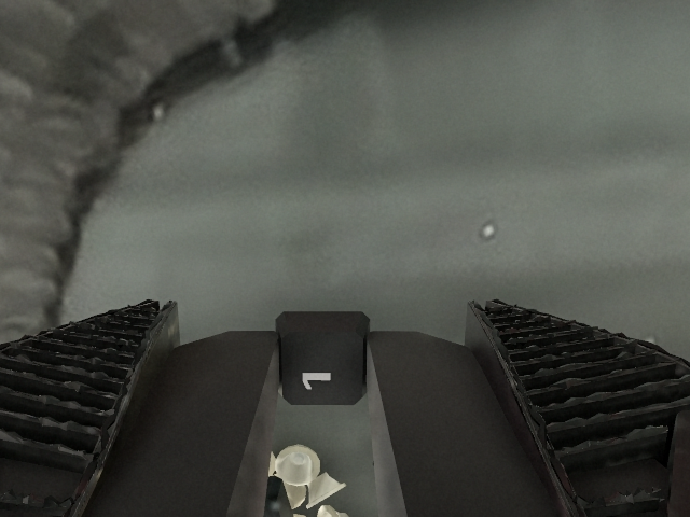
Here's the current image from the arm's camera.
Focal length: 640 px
The range from the camera to the spot at x=389, y=413 is 8 cm.
The distance from the spot at x=389, y=413 to the rubber dome at pixel x=295, y=464 is 9 cm.
Looking at the dark grey keycap at pixel x=330, y=362 and the rubber dome at pixel x=295, y=464, what sits nearer the lens is the dark grey keycap.
